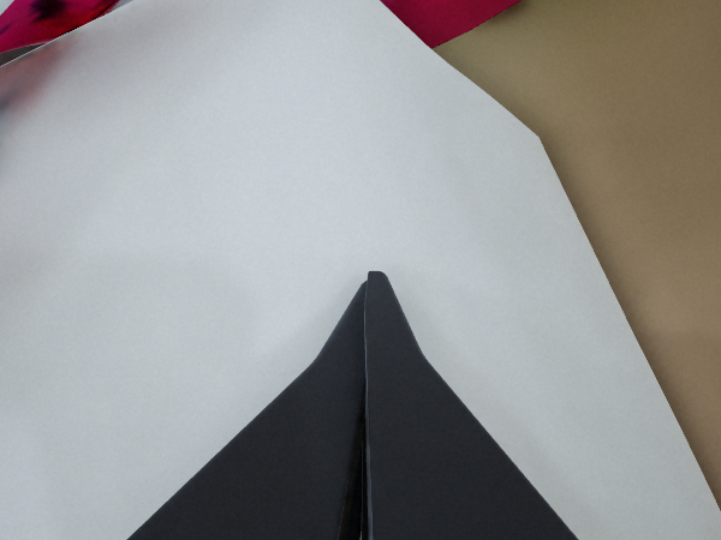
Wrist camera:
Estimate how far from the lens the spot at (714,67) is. 17.4 cm.
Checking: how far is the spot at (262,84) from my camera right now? 13.1 cm.
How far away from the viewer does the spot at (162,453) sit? 10.7 cm.
